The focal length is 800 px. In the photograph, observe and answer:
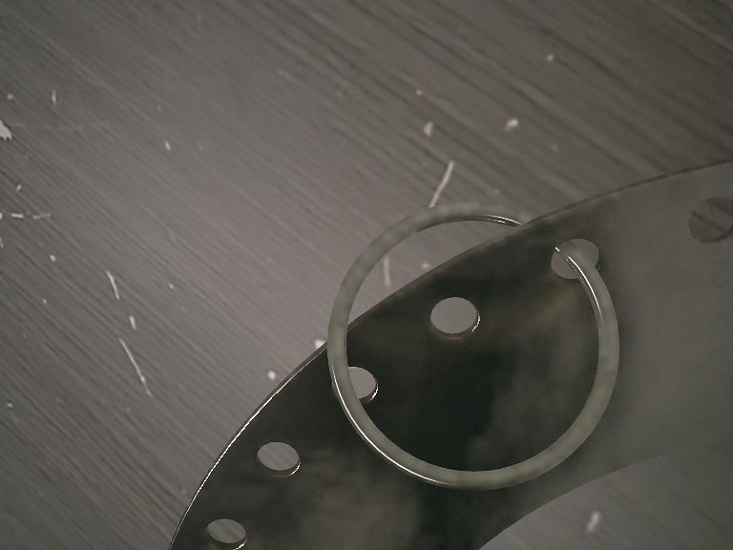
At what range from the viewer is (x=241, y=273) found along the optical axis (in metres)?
0.237

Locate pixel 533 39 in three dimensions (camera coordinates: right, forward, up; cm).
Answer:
(3.9, 19.0, 5.6)

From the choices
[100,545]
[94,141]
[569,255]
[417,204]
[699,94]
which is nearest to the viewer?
[569,255]

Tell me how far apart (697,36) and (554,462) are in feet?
0.471

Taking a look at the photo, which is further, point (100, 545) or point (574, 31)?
point (100, 545)

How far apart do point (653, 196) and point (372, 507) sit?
1.59 inches

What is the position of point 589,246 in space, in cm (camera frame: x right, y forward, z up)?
(5.4, 19.4, 0.7)

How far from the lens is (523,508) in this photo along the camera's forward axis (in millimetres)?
80

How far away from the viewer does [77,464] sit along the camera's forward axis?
0.280m

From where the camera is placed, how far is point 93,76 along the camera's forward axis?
0.805ft

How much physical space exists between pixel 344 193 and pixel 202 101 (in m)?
0.051

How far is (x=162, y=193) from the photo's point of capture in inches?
9.57

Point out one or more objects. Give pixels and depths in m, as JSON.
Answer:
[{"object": "flat metal ring", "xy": [554, 399], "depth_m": 0.074}]

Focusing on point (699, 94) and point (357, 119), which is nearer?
point (699, 94)

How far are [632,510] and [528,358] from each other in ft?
0.492

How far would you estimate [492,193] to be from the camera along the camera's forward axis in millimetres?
202

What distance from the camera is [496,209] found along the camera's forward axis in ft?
0.221

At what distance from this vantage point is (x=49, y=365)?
0.277 m
